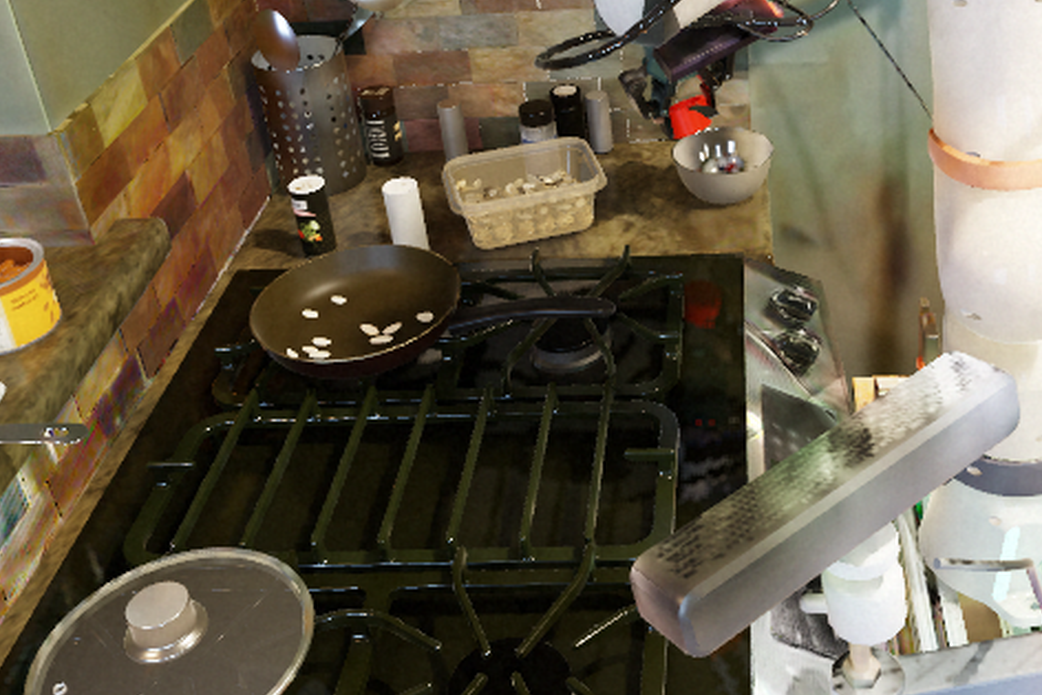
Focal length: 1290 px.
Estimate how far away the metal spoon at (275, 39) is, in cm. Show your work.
Real size ~ 7.8 cm
Opposite edges: (261, 11), (290, 70)
Apparent size = sqrt((290 - 261)**2 + (70 - 11)**2) = 66 px
Depth = focal length * real size / apparent size = 1290 * 7.8 / 66 = 152.5 cm
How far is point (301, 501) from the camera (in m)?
1.145
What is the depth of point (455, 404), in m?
1.214
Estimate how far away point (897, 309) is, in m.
1.862
